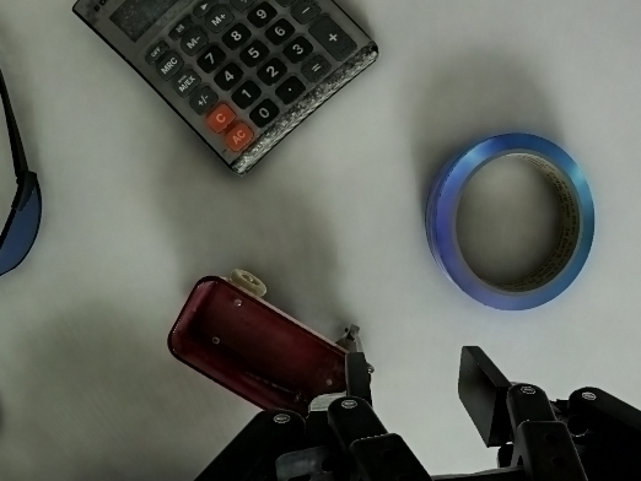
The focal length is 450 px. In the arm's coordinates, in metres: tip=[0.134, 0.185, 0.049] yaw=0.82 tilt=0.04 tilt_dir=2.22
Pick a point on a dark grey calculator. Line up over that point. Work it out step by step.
Dark grey calculator: pixel (186, 16)
Going straight down, the gripper lands at: (381, 303)
Gap right in the picture: about -0.103 m
Gap up in the picture: about 0.166 m
Picture right, in the arm's axes = (cos(yaw), sin(yaw)) = (cos(0.82), sin(0.82)) = (0.682, 0.731)
Picture up, in the arm's axes = (-sin(yaw), cos(yaw)) = (-0.731, 0.682)
Move = gap right * picture right + gap up * picture up = -0.103 * (0.682, 0.731) + 0.166 * (-0.731, 0.682) = (-0.192, 0.038) m
New position = tip + move = (0.134, 0.185) + (-0.192, 0.038) = (-0.058, 0.223) m
Distance to move = sqrt((-0.192)^2 + 0.038^2) = 0.196 m
Lined up to begin with (within 0.02 m)? 0.196 >= 0.02, so no
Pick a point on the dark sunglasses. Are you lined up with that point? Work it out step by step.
Dark sunglasses: pixel (5, 259)
Going straight down, the gripper lands at: (381, 303)
Gap right in the picture: about -0.219 m
Gap up in the picture: about 0.042 m
Picture right, in the arm's axes = (cos(yaw), sin(yaw)) = (cos(0.82), sin(0.82)) = (0.682, 0.731)
Picture up, in the arm's axes = (-sin(yaw), cos(yaw)) = (-0.731, 0.682)
Move = gap right * picture right + gap up * picture up = -0.219 * (0.682, 0.731) + 0.042 * (-0.731, 0.682) = (-0.180, -0.131) m
New position = tip + move = (0.134, 0.185) + (-0.180, -0.131) = (-0.046, 0.054) m
Distance to move = sqrt((-0.180)^2 + (-0.131)^2) = 0.223 m
Lined up (within 0.02 m)? 0.223 >= 0.02, so no
